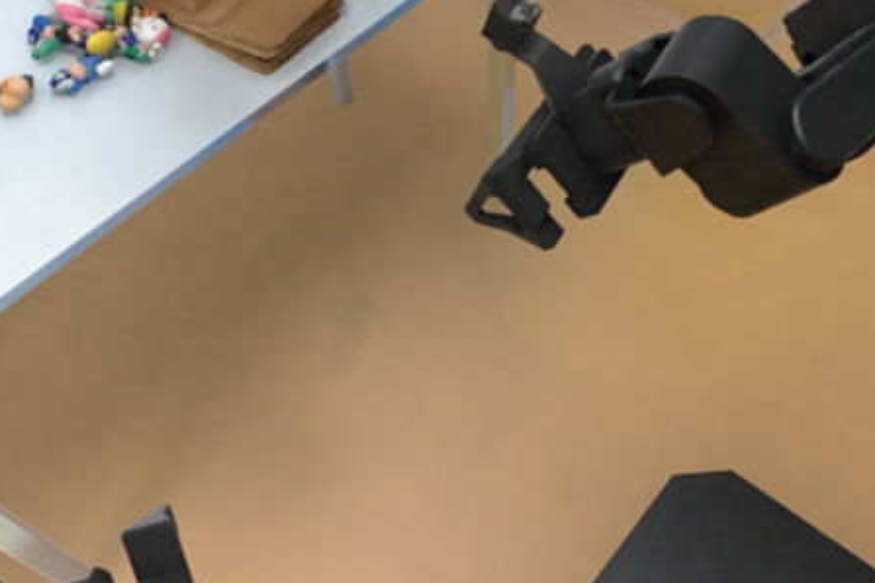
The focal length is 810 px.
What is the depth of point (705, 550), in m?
1.141
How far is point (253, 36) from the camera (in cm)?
104.1
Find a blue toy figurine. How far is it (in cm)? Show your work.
Pixel: (81, 77)
Edge pixels: (57, 88), (103, 59)
Apparent size = sqrt((103 - 57)^2 + (88 - 59)^2) = 54 px
Physical size: about 6.9 cm
Distance from the camera = focal length * physical size / apparent size = 810 * 6.9 / 54 = 103.5 cm
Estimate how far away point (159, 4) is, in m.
1.108
